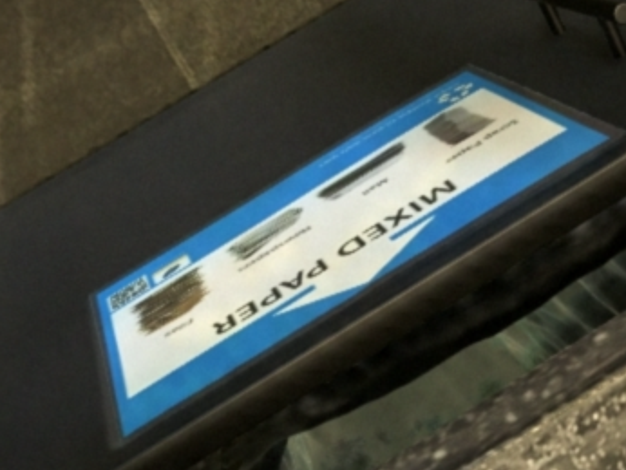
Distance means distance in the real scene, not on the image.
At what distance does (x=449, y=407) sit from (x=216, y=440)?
0.643 meters

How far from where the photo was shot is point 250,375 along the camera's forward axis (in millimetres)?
598

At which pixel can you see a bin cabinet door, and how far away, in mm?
(181,324), 693 mm

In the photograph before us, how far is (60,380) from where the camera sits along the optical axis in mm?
718

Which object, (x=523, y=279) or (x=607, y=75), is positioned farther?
(x=607, y=75)

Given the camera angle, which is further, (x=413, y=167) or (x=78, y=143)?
(x=78, y=143)

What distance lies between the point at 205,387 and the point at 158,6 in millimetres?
673

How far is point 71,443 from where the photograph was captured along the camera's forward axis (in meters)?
0.634

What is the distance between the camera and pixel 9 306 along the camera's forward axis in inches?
35.13

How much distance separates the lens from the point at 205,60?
4.042ft

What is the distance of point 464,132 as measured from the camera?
0.723 metres

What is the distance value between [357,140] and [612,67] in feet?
0.578

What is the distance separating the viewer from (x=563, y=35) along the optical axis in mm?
796

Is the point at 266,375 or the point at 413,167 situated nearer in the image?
the point at 266,375

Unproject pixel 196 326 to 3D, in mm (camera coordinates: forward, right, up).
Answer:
(680, -63, -49)

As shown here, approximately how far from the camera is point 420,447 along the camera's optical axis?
17.57 inches

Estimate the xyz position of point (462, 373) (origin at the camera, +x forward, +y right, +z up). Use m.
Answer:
(1.259, 0.150, -0.139)

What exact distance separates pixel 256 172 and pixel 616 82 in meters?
0.280
